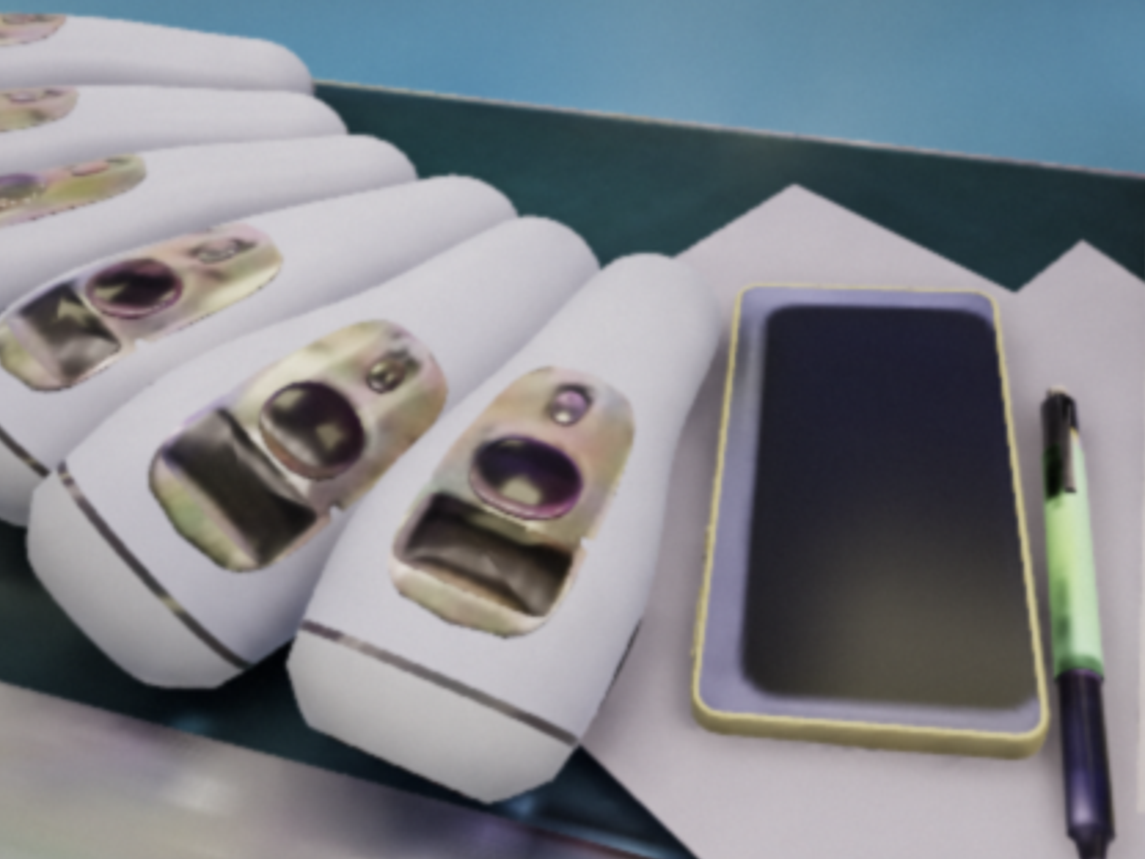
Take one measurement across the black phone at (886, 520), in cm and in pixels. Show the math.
True size ≈ 8.1 cm
Endpoints: (710, 514), (1025, 526)
Size in pixels = √((1025 − 710)² + (526 − 514)²) = 315 px
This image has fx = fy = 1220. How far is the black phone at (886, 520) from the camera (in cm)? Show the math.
Distance = focal length × true size / size in pixels = 1220 × 8.1 / 315 = 31.4 cm
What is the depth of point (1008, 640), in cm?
28.9
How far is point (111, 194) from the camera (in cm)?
37.4
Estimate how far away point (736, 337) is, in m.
0.372
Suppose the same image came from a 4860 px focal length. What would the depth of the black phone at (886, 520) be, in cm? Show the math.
Distance = focal length × true size / size in pixels = 4860 × 8.1 / 315 = 125.0 cm
